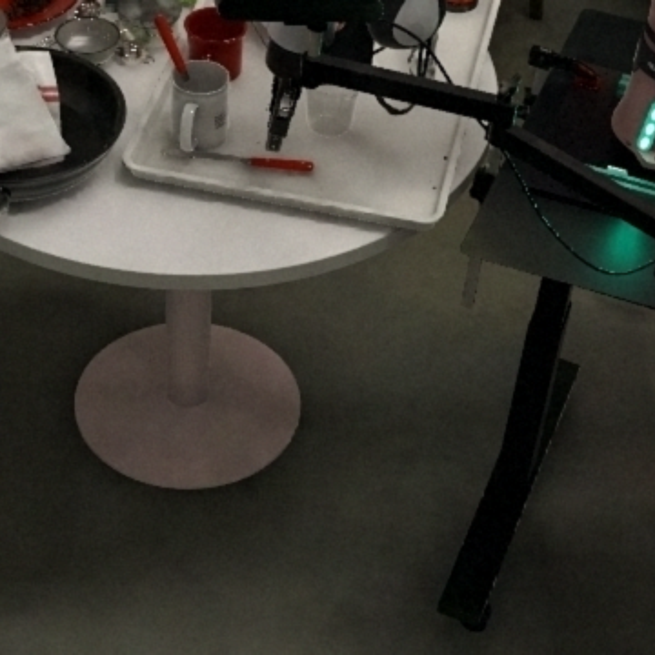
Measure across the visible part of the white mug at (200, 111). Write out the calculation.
Real span ~ 12.5 cm
Endpoints: (200, 60), (200, 151)
Apparent span = 151 - 60 = 91 px
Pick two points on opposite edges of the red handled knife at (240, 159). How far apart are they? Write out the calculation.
Real span ~ 21.1 cm
Endpoints: (162, 153), (314, 166)
Apparent span = sqrt((314 - 162)**2 + (166 - 153)**2) = 153 px
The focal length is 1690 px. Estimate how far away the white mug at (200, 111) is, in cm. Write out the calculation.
Distance = focal length * real span / apparent span = 1690 * 12.5 / 91 = 232.1 cm
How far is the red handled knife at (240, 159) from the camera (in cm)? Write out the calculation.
Distance = focal length * real span / apparent span = 1690 * 21.1 / 153 = 233.1 cm
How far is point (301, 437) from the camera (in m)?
2.96
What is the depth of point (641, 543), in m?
2.82
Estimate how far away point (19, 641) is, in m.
2.62
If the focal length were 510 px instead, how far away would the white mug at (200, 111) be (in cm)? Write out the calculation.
Distance = focal length * real span / apparent span = 510 * 12.5 / 91 = 70.1 cm
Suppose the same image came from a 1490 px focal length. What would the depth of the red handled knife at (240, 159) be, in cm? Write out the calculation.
Distance = focal length * real span / apparent span = 1490 * 21.1 / 153 = 205.5 cm
